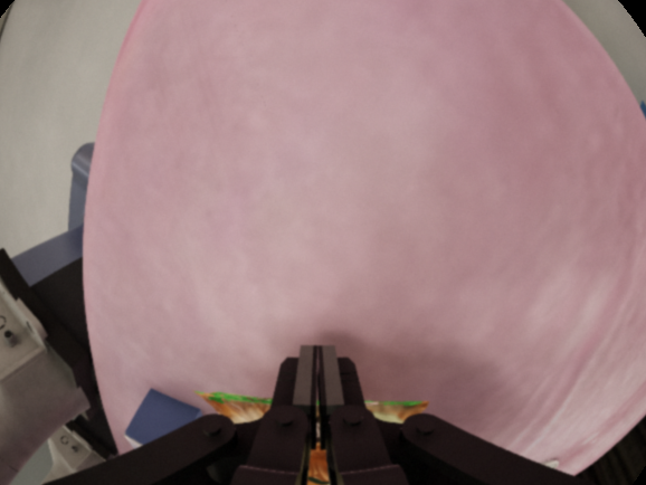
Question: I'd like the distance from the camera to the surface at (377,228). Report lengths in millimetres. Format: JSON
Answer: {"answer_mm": 105}

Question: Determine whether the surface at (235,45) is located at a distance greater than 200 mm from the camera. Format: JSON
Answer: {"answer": false}

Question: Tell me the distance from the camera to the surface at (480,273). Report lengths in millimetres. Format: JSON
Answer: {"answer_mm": 105}

